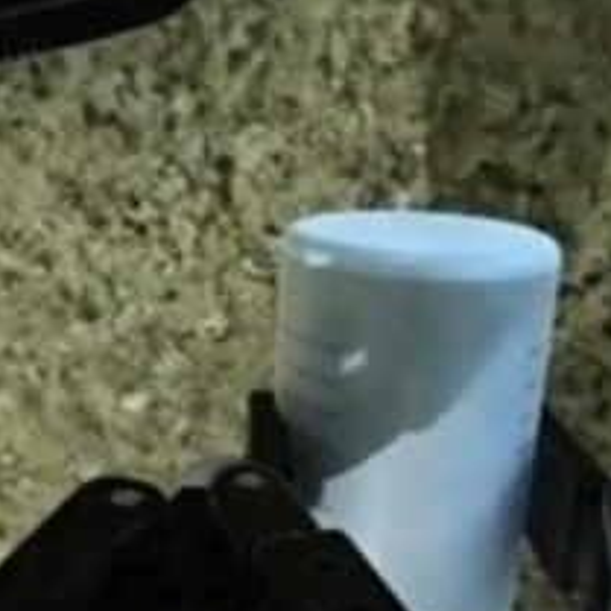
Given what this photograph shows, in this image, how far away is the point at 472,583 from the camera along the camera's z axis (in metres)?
0.142

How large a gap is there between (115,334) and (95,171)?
54 millimetres

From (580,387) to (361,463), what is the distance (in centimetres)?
14.6

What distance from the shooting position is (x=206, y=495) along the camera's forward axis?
0.404 feet

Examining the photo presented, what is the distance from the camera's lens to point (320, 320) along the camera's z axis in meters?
0.133

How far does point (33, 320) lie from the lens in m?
0.254

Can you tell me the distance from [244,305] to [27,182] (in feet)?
0.260

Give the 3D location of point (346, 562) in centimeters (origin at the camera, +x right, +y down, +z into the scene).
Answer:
(0.4, 3.0, 9.1)

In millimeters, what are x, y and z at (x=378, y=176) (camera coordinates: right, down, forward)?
(21, -39, 240)

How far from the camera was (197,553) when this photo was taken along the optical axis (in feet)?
0.365

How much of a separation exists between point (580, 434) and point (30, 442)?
0.611 feet

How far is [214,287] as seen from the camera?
0.250 meters

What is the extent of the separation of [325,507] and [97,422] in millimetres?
146

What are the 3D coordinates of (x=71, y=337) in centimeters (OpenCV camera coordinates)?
(-7.9, 1.1, 25.5)

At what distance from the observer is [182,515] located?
11.6 cm

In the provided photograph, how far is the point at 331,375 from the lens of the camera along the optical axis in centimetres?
13.4

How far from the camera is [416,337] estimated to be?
4.99 inches
